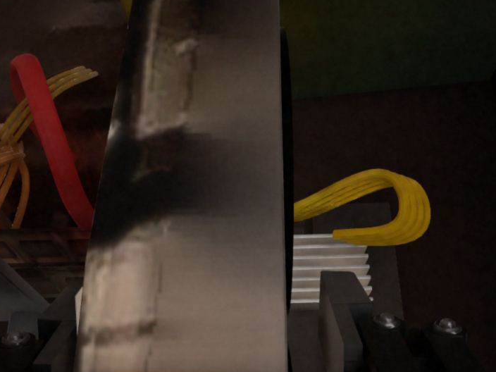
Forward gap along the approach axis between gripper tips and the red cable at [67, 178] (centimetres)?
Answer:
6.3 cm
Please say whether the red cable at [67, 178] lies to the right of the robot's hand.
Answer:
no
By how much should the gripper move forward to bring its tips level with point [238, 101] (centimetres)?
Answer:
0.8 cm
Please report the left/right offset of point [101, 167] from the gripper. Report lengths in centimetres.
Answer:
5.2 cm to the left
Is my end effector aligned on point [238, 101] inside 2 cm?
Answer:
no
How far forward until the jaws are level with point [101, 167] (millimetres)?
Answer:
132 mm
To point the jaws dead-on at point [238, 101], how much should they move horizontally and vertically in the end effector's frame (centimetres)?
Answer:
0.6 cm to the right, 4.5 cm up
